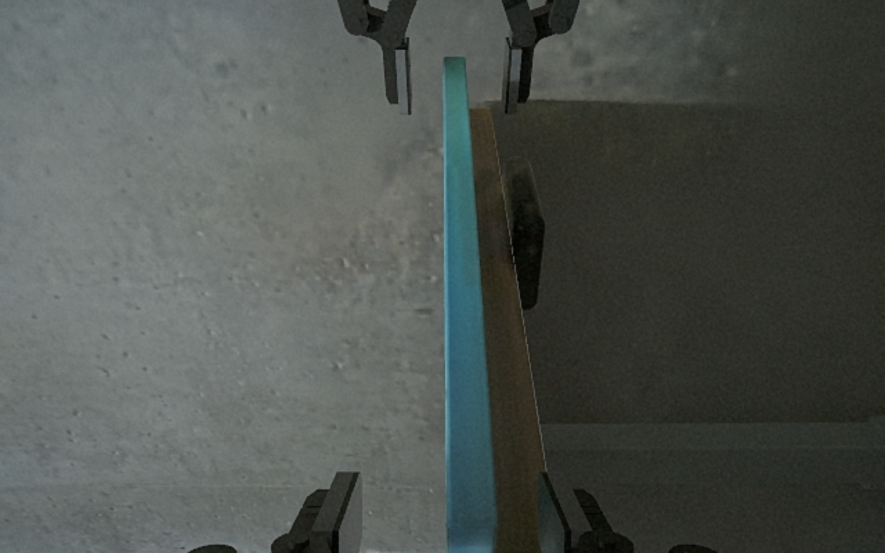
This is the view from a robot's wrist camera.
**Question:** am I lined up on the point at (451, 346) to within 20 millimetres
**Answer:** no

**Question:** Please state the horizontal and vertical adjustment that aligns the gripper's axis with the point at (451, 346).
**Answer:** right: 1 millimetre, up: 43 millimetres

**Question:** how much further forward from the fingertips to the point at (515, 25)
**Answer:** 161 millimetres

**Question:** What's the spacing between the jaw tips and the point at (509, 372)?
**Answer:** 102 millimetres

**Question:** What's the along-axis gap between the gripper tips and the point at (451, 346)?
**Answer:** 21 millimetres

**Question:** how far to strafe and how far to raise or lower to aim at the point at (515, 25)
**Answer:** right: 35 millimetres, up: 179 millimetres

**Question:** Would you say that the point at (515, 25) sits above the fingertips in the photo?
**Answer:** yes

